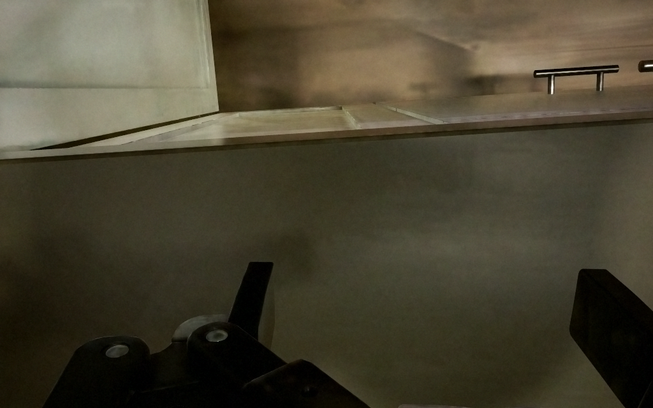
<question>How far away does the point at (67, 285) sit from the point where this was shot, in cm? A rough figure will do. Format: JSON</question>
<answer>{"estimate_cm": 24}</answer>
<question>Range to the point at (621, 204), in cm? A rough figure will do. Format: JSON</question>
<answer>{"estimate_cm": 23}</answer>
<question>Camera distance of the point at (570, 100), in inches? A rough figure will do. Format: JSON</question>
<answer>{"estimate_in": 24}</answer>
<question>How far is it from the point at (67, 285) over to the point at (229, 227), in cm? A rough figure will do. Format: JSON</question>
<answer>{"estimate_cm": 8}</answer>
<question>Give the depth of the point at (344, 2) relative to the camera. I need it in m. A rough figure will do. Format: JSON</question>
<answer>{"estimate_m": 1.10}</answer>
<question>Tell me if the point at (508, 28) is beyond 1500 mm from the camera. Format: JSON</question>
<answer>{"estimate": false}</answer>
